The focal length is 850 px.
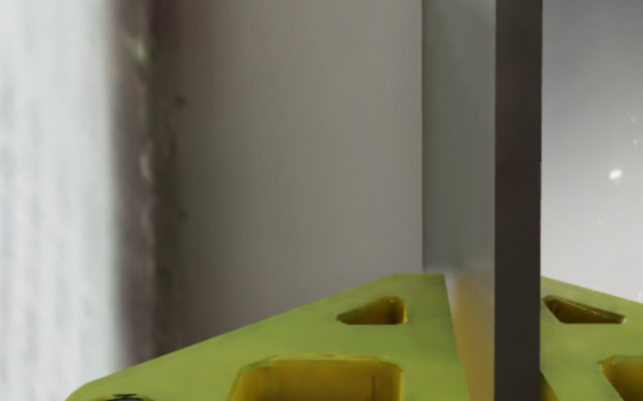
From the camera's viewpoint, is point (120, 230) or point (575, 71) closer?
point (120, 230)

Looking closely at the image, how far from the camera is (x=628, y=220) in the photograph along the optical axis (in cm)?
32.6

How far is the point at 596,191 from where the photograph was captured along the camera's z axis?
0.327m

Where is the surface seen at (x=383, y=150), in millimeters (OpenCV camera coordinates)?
(8, -6, 109)

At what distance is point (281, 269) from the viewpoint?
0.113 meters

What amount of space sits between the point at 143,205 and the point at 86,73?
0.064ft

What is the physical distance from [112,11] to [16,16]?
0.014 meters

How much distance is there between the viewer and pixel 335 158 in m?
0.111

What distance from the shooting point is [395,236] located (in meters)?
0.109

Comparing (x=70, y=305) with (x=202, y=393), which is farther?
(x=70, y=305)

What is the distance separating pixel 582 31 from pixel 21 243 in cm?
25.8

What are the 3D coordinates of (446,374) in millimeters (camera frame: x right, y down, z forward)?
(8, 12, 56)

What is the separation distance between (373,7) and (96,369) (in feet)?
0.203

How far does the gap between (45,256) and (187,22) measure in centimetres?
3.8

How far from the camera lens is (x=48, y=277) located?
0.394 ft

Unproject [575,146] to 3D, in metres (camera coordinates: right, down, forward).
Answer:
(0.098, -0.021, 0.328)

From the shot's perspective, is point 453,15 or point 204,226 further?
point 204,226

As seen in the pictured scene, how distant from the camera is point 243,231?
11.4cm

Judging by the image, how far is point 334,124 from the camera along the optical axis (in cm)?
11.1

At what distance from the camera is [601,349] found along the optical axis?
0.060 meters

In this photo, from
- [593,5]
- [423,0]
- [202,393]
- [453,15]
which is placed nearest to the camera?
[202,393]

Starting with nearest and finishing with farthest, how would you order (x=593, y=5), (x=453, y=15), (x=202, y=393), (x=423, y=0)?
1. (x=202, y=393)
2. (x=453, y=15)
3. (x=423, y=0)
4. (x=593, y=5)
